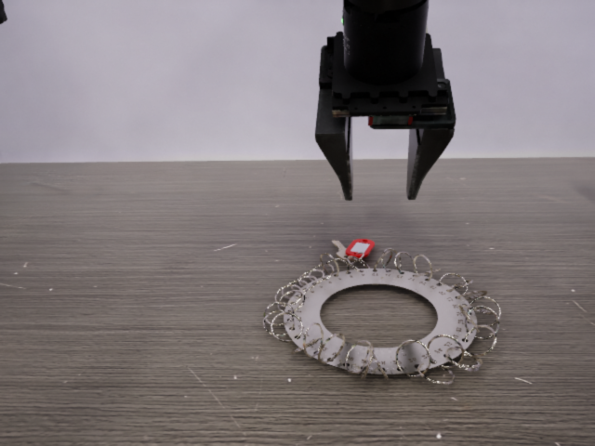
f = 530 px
nearest to cam (the spot at [157, 153]|the spot at [385, 330]): The spot at [385, 330].
nearest to cam (the silver keyring at [452, 326]|the spot at [587, 169]): The silver keyring at [452, 326].
nearest to cam (the spot at [342, 303]|the spot at [251, 363]): The spot at [251, 363].
the spot at [411, 107] depth: 14.5 in.
the spot at [318, 311] observed depth: 15.8 in.
real distance the silver keyring at [452, 326] to the spot at [342, 303]: 3.4 in.
